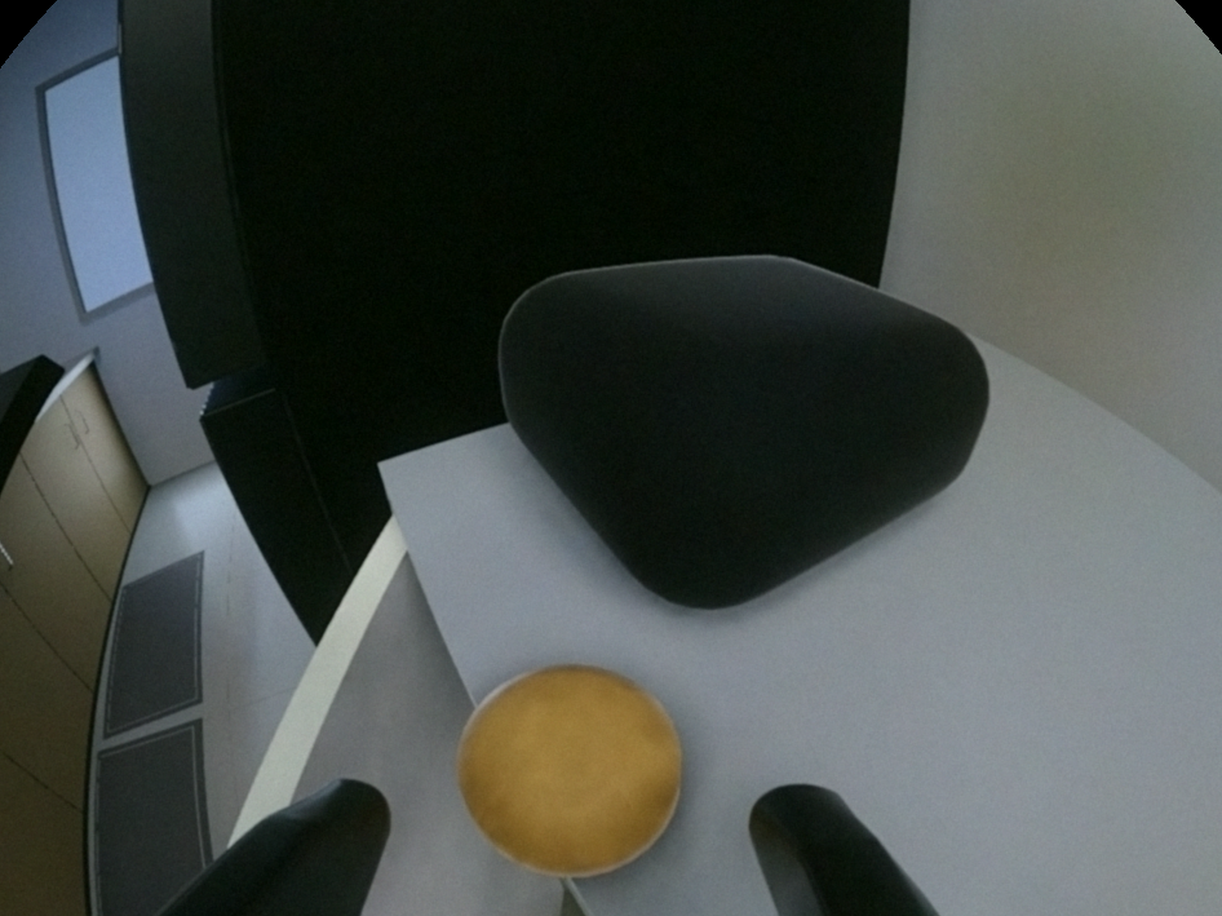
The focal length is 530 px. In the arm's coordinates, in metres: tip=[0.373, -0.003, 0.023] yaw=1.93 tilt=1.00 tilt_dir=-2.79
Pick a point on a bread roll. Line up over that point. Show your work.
Bread roll: pixel (538, 778)
Where the gripper would land: (571, 832)
Offset right in the image ≈ -0.008 m
Offset up in the image ≈ 0.010 m
Image right, in the arm's axes = (cos(yaw), sin(yaw)) = (cos(1.93), sin(1.93)) = (-0.352, 0.936)
Image up, in the arm's axes = (-sin(yaw), cos(yaw)) = (-0.936, -0.352)
Move = offset right · image right + offset up · image up = -0.008 · (-0.352, 0.936) + 0.010 · (-0.936, -0.352) = (-0.007, -0.011) m
Target = tip + move = (0.373, -0.003) + (-0.007, -0.011) = (0.366, -0.014) m
Length of the move = √((-0.007)² + (-0.011)²) = 0.013 m
Lined up to begin with (within 0.02 m)? 0.013 < 0.02, so yes
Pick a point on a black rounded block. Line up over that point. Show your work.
Black rounded block: pixel (743, 403)
Where the gripper would land: (571, 832)
Offset right in the image ≈ 0.041 m
Offset up in the image ≈ 0.081 m
Image right, in the arm's axes = (cos(yaw), sin(yaw)) = (cos(1.93), sin(1.93)) = (-0.352, 0.936)
Image up, in the arm's axes = (-sin(yaw), cos(yaw)) = (-0.936, -0.352)
Move = offset right · image right + offset up · image up = 0.041 · (-0.352, 0.936) + 0.081 · (-0.936, -0.352) = (-0.090, 0.010) m
Target = tip + move = (0.373, -0.003) + (-0.090, 0.010) = (0.283, 0.007) m
Length of the move = √((-0.090)² + 0.010²) = 0.091 m
Lined up to begin with (within 0.02 m)? 0.091 ≥ 0.02, so no
